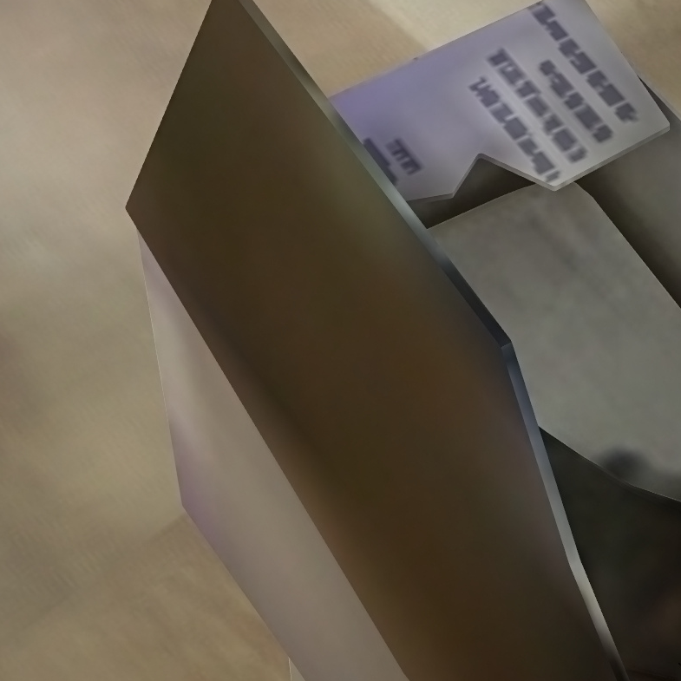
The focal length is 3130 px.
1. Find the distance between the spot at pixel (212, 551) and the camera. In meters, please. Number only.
1.60
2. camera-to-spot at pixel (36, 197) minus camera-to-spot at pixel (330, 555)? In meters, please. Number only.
0.95
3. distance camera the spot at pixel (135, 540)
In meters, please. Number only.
1.61
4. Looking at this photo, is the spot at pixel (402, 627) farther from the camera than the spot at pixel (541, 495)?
yes
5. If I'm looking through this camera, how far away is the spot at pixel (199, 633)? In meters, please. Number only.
1.58
